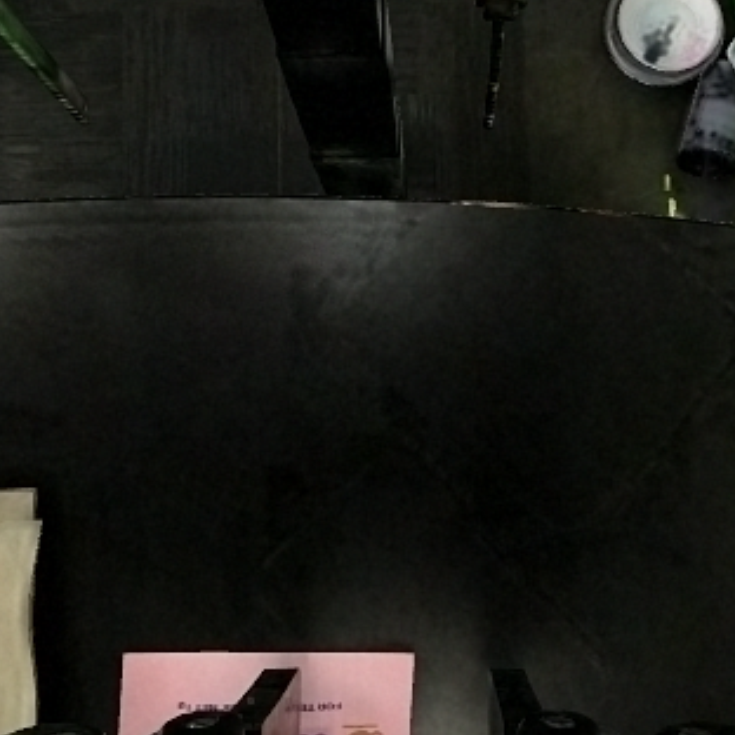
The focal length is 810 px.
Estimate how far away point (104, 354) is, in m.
0.18
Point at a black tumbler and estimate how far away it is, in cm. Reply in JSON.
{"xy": [712, 154], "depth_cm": 120.9}
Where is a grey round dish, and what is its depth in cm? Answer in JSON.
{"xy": [660, 76], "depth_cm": 121.7}
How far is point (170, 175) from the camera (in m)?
1.21
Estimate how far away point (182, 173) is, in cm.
121.1
